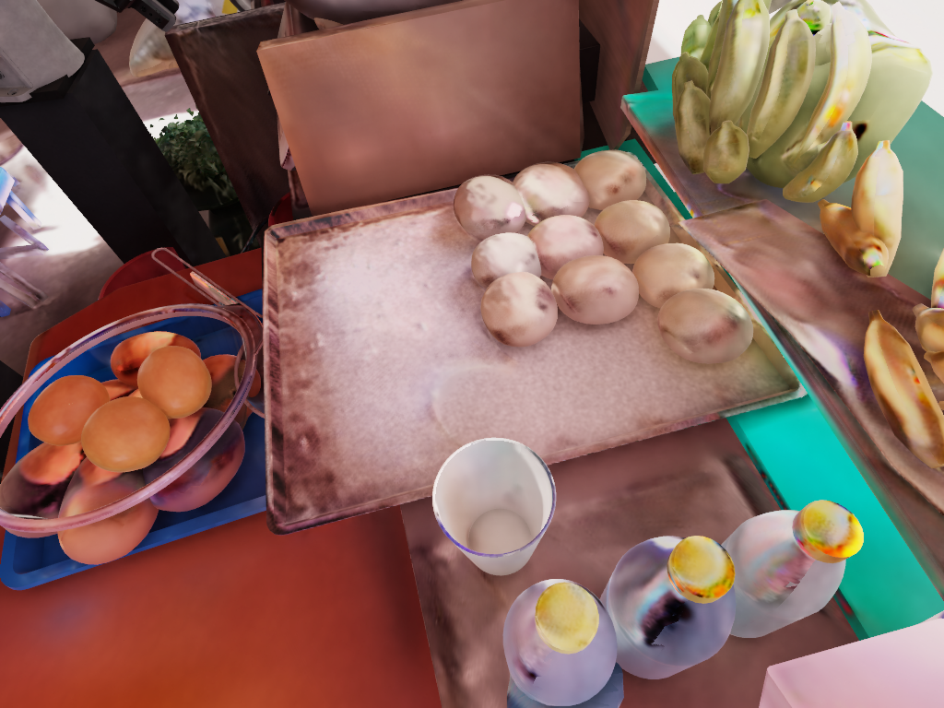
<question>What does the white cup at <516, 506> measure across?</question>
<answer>82 mm.</answer>
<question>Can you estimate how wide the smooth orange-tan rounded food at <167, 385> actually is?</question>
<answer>73 mm.</answer>
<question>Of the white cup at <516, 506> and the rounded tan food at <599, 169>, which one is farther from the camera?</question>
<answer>The rounded tan food.</answer>
